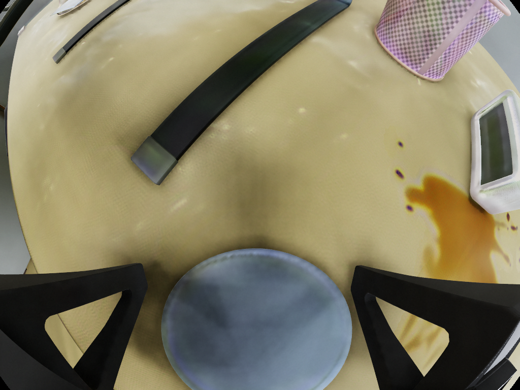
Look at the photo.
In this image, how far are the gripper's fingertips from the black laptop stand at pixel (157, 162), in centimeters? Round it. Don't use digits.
Eight centimetres.
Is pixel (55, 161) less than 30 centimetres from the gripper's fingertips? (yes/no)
Yes.
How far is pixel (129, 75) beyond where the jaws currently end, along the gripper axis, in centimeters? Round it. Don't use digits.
Seven centimetres.
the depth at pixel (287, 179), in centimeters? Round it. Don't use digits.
Eleven centimetres.
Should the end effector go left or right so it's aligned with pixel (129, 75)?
Left.
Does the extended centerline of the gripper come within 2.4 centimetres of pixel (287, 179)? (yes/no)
No.
